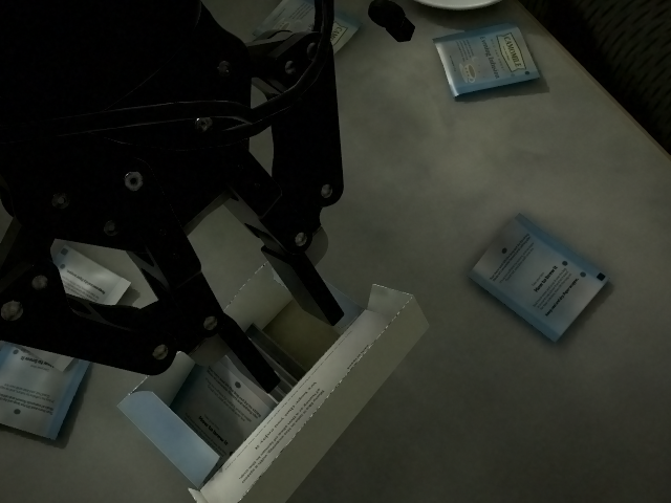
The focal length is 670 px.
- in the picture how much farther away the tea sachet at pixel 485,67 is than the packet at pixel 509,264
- 85 mm.
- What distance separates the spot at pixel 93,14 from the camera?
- 150 mm.
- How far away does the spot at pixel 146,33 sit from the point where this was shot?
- 159 mm.
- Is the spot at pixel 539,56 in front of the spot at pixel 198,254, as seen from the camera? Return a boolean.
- False
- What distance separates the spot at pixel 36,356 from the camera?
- 459 mm.
